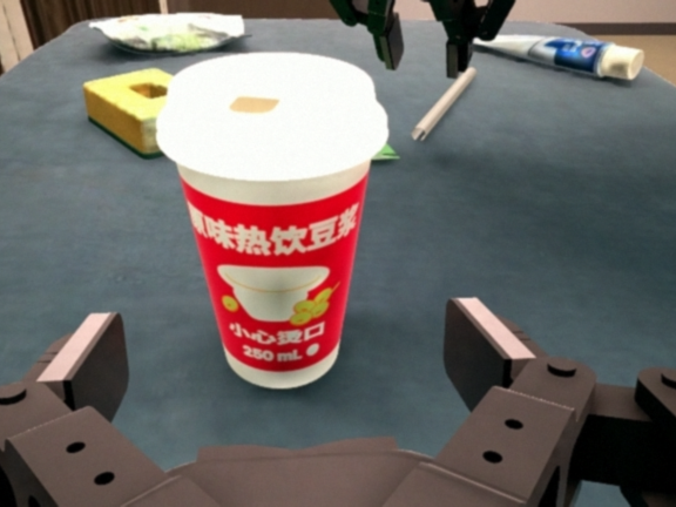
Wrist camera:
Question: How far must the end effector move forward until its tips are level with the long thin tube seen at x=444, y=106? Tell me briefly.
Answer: Approx. 35.2 cm.

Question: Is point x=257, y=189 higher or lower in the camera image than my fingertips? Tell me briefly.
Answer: Point x=257, y=189 is higher in the camera image.

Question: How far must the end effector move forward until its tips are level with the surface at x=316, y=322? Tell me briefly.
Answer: Approx. 5.5 cm.

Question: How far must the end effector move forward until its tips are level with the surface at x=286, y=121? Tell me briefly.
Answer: Approx. 2.1 cm.

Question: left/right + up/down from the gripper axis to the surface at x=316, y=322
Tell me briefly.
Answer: Move 1.3 cm right and 2.2 cm down.

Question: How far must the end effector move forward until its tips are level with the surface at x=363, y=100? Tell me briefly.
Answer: Approx. 3.5 cm.

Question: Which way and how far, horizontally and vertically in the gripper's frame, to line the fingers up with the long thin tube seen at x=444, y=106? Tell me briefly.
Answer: Shift 15.0 cm right and 5.1 cm up.

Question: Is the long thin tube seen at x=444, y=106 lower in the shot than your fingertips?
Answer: No.

